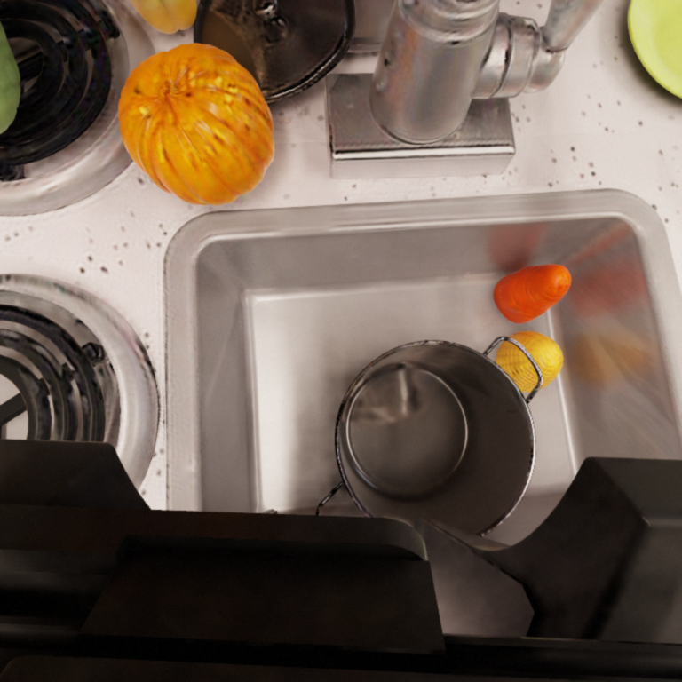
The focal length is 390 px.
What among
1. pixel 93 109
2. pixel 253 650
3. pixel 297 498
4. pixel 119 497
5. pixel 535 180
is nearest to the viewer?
pixel 253 650

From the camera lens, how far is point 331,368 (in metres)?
0.247

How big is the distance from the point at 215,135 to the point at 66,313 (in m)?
0.104

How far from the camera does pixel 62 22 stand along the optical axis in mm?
181

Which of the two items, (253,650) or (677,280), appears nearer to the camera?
(253,650)

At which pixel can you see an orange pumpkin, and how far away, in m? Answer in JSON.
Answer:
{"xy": [213, 109], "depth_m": 0.143}

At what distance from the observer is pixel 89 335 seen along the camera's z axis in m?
0.174

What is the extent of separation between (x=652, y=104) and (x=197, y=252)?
0.252 metres

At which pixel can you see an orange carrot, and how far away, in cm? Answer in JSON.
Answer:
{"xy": [513, 303], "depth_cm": 23.3}

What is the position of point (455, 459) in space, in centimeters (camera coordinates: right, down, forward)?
(7.1, 7.4, 24.1)

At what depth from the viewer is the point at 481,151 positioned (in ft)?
0.603

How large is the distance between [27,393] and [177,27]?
189 millimetres

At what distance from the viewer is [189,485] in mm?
166

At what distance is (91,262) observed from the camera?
0.601ft

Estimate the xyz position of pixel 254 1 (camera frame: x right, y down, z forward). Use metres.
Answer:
(-0.041, -0.162, 0.185)

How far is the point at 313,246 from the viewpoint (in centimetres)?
20.0

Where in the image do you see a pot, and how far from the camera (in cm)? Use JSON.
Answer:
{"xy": [458, 459], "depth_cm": 24.1}

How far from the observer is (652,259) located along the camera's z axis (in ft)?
0.626

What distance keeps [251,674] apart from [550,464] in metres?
0.261

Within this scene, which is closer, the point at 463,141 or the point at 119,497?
the point at 119,497
